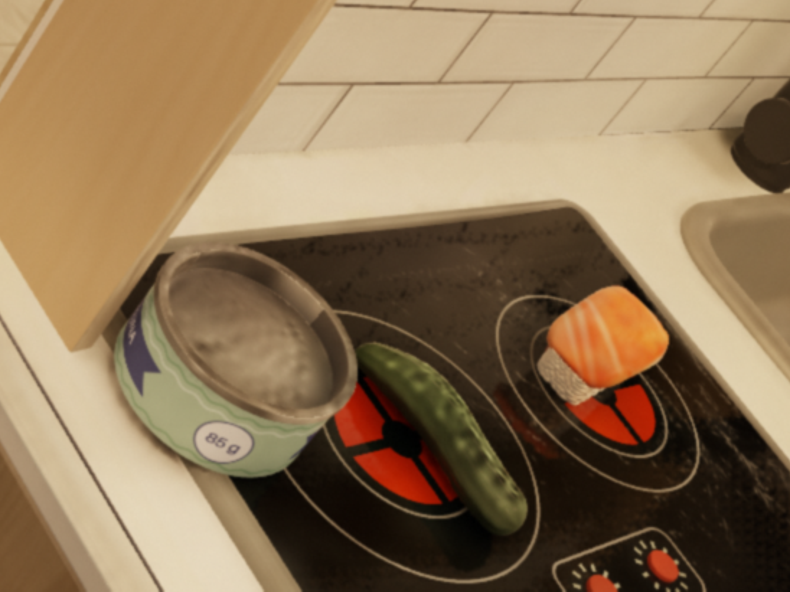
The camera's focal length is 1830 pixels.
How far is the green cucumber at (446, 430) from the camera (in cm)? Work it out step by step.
True span ≈ 7.5 cm
Edges: (379, 343), (520, 526)
Span in pixels = √((520 − 379)² + (526 − 343)²) = 231 px
Distance from the camera = focal length × true span / span in pixels = 1830 × 7.5 / 231 = 59.4 cm
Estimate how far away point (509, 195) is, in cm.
74.7
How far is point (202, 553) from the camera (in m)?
0.502
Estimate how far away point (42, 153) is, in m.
0.534
